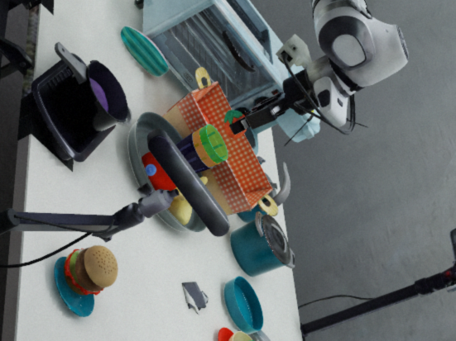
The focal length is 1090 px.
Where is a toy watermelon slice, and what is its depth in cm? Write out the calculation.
Pixel: (145, 53)
Endpoints: (123, 27), (164, 74)
Apparent size = sqrt((164 - 123)^2 + (74 - 27)^2) = 62 px
Actual size ≈ 13.0 cm
Depth = focal length * actual size / apparent size = 1090 * 13.0 / 62 = 228.5 cm
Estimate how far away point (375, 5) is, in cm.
342.5
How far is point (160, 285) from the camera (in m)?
1.893
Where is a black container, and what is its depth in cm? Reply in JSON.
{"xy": [73, 93], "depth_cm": 181.7}
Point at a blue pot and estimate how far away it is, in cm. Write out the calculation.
Pixel: (257, 248)
Endpoints: (240, 227), (274, 269)
Apparent size = sqrt((274 - 240)^2 + (269 - 227)^2) = 54 px
Actual size ≈ 11.2 cm
Depth = focal length * actual size / apparent size = 1090 * 11.2 / 54 = 226.1 cm
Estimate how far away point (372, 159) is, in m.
3.132
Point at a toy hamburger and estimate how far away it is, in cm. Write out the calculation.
Pixel: (80, 275)
Endpoints: (63, 270), (118, 270)
Apparent size = 118 - 63 = 55 px
Actual size ≈ 8.1 cm
Depth = focal length * actual size / apparent size = 1090 * 8.1 / 55 = 160.5 cm
